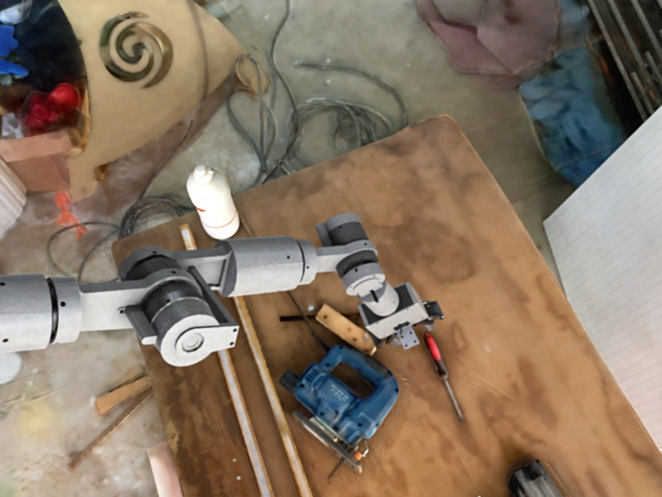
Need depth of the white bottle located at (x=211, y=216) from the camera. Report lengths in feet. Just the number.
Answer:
4.7
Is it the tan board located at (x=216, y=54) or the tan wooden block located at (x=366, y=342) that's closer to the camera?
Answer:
tan wooden block
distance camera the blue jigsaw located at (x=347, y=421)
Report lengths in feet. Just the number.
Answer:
4.2
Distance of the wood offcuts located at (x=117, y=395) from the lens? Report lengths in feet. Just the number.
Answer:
7.3
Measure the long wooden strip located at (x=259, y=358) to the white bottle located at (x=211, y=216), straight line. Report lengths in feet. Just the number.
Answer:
1.0
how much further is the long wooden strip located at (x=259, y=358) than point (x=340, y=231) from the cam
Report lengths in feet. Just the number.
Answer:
1.3
